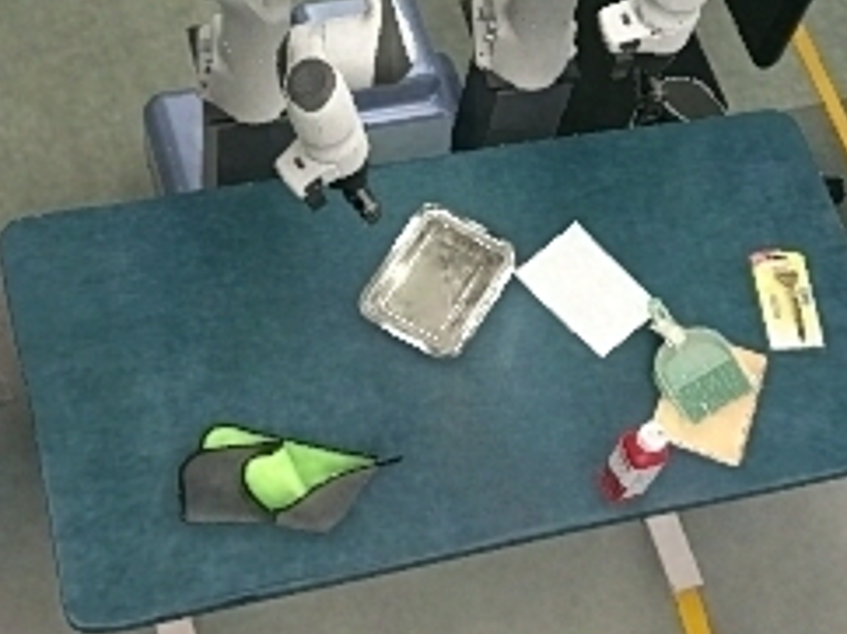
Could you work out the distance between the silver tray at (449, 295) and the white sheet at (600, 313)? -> 0.25 m.
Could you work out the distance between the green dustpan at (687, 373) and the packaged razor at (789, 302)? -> 0.26 m.
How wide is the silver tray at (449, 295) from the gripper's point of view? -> 0.19 m.
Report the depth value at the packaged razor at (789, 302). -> 2.47 m.
